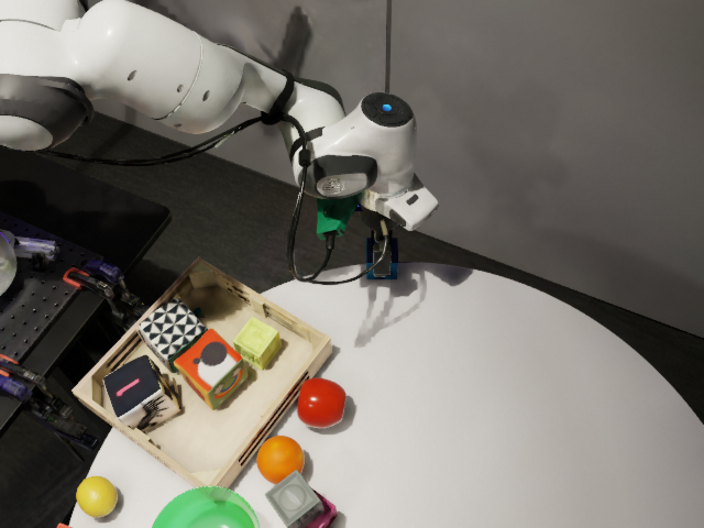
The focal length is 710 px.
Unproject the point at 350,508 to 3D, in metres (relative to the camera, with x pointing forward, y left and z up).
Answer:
(1.044, 0.002, -0.361)

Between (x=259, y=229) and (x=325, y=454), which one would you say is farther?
(x=259, y=229)

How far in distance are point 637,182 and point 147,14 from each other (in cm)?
126.3

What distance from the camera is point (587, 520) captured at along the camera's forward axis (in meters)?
1.03

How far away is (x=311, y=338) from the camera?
44.86 inches

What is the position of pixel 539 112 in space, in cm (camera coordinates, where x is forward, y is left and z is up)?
(162.0, -42.9, 34.6)

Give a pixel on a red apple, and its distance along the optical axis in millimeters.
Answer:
(327, 396), 1064 millimeters

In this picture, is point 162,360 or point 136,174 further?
point 136,174

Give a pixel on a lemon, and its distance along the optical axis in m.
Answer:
(89,498), 1.009 m

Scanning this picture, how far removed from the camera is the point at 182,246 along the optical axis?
2.21 m

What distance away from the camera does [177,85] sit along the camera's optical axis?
76.8 centimetres

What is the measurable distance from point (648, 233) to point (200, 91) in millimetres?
1341

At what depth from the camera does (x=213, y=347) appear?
1098 millimetres

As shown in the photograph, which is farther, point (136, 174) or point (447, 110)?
point (136, 174)

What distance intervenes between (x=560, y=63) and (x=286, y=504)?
1062 millimetres

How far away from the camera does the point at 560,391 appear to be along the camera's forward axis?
1.14 meters

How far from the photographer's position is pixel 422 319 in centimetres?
121.4

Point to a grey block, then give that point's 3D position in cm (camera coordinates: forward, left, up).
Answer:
(288, 503), at (94.6, 8.5, -32.0)

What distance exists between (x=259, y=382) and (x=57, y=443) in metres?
0.99

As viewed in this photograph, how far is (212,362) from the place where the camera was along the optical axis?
3.562 feet

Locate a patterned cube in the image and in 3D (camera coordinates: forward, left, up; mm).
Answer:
(206, 360), at (1088, 224, -148)

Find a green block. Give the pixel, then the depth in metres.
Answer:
(251,341), 1.134 metres
